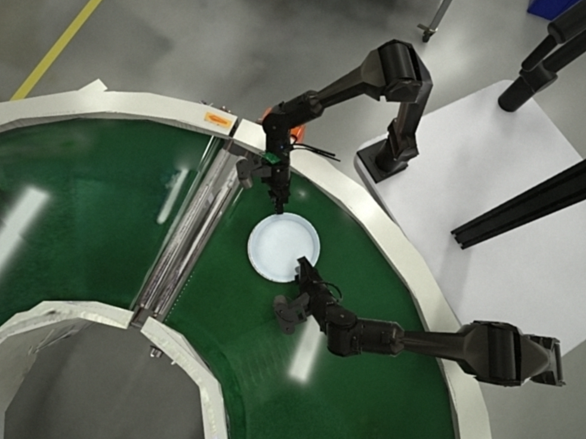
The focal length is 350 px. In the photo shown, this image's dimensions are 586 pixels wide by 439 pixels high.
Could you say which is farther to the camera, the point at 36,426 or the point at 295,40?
the point at 295,40

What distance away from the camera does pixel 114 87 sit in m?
1.97

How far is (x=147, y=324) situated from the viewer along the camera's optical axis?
2.653 ft

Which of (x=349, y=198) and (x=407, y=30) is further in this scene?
(x=407, y=30)

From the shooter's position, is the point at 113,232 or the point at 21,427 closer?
the point at 113,232

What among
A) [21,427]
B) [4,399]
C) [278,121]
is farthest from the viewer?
[21,427]

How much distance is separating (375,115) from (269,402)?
66.26 inches

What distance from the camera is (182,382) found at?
153.9cm

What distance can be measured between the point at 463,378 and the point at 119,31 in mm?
2445

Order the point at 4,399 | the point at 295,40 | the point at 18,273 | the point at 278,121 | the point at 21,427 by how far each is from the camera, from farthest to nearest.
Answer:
the point at 295,40
the point at 21,427
the point at 4,399
the point at 18,273
the point at 278,121

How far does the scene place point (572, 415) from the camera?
5.230ft

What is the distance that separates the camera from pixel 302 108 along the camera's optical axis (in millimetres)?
679

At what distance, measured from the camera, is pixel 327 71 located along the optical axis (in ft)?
6.87

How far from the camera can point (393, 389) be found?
0.83 m

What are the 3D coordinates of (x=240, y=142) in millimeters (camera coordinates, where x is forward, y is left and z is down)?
(979, 147, -217)

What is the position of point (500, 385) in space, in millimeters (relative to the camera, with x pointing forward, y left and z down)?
(541, -326, 259)

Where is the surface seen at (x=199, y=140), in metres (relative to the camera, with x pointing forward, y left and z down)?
(1.000, 0.269, -0.228)

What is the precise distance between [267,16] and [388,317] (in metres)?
2.06

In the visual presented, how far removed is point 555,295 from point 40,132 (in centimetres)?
149.4

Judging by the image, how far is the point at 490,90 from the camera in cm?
113.1

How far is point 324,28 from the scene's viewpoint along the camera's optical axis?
2190 mm

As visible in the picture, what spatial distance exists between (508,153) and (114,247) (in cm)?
116.9

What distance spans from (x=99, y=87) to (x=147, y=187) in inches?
13.96
